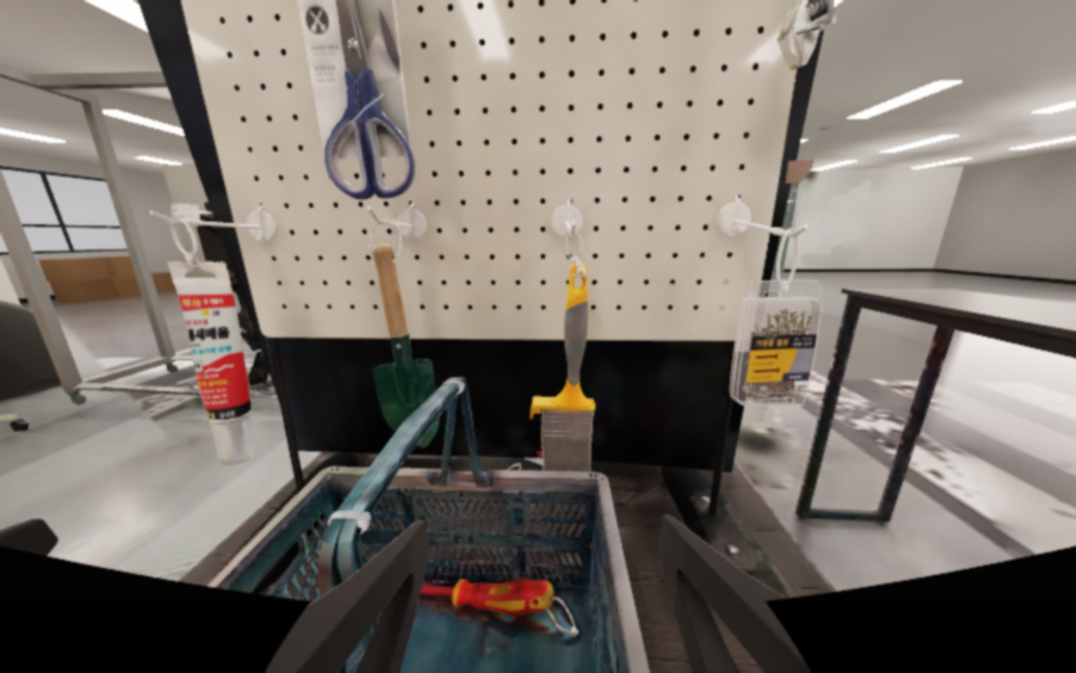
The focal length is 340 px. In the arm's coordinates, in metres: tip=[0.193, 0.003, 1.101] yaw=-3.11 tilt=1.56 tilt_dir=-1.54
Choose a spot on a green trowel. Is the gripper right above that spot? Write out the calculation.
Green trowel: at (415, 387)
Going straight down, the gripper lands: below the picture
Error right in the picture ~ -0.130 m
Error up in the picture ~ 0.240 m
Picture right, in the arm's axes = (cos(yaw), sin(yaw)) = (cos(-3.11), sin(-3.11)) = (-1.000, -0.032)
Picture up, in the arm's axes = (-sin(yaw), cos(yaw)) = (0.032, -1.000)
Move = error right * picture right + error up * picture up = -0.130 * (-1.000, -0.032) + 0.240 * (0.032, -1.000) = (0.138, -0.236) m
New position = tip + move = (0.193, 0.003) + (0.138, -0.236) = (0.331, -0.233) m
Distance to move = sqrt(0.138**2 + (-0.236)**2) = 0.273 m
Lined up (within 0.02 m)? 0.273 >= 0.02, so no
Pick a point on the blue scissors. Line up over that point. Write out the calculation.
Blue scissors: at (366, 107)
Going straight down, the gripper lands: below the picture
Error right in the picture ~ -0.136 m
Error up in the picture ~ 0.221 m
Picture right, in the arm's axes = (cos(yaw), sin(yaw)) = (cos(-3.11), sin(-3.11)) = (-1.000, -0.032)
Picture up, in the arm's axes = (-sin(yaw), cos(yaw)) = (0.032, -1.000)
Move = error right * picture right + error up * picture up = -0.136 * (-1.000, -0.032) + 0.221 * (0.032, -1.000) = (0.143, -0.217) m
New position = tip + move = (0.193, 0.003) + (0.143, -0.217) = (0.336, -0.214) m
Distance to move = sqrt(0.143**2 + (-0.217)**2) = 0.260 m
Lined up before moving (within 0.02 m)? 0.260 >= 0.02, so no
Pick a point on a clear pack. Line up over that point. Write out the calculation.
Clear pack: at (761, 348)
Going straight down, the gripper lands: below the picture
Error right in the picture ~ 0.197 m
Error up in the picture ~ 0.198 m
Picture right, in the arm's axes = (cos(yaw), sin(yaw)) = (cos(-3.11), sin(-3.11)) = (-1.000, -0.032)
Picture up, in the arm's axes = (-sin(yaw), cos(yaw)) = (0.032, -1.000)
Move = error right * picture right + error up * picture up = 0.197 * (-1.000, -0.032) + 0.198 * (0.032, -1.000) = (-0.191, -0.204) m
New position = tip + move = (0.193, 0.003) + (-0.191, -0.204) = (0.002, -0.201) m
Distance to move = sqrt((-0.191)**2 + (-0.204)**2) = 0.279 m
Lined up before moving (within 0.02 m)? 0.279 >= 0.02, so no
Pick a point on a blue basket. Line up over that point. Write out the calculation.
Blue basket: at (516, 641)
Going straight down, the gripper lands: below the picture
Error right in the picture ~ -0.026 m
Error up in the picture ~ 0.148 m
Picture right, in the arm's axes = (cos(yaw), sin(yaw)) = (cos(-3.11), sin(-3.11)) = (-1.000, -0.032)
Picture up, in the arm's axes = (-sin(yaw), cos(yaw)) = (0.032, -1.000)
Move = error right * picture right + error up * picture up = -0.026 * (-1.000, -0.032) + 0.148 * (0.032, -1.000) = (0.031, -0.147) m
New position = tip + move = (0.193, 0.003) + (0.031, -0.147) = (0.224, -0.144) m
Distance to move = sqrt(0.031**2 + (-0.147)**2) = 0.150 m
Lined up before moving (within 0.02 m)? 0.150 >= 0.02, so no
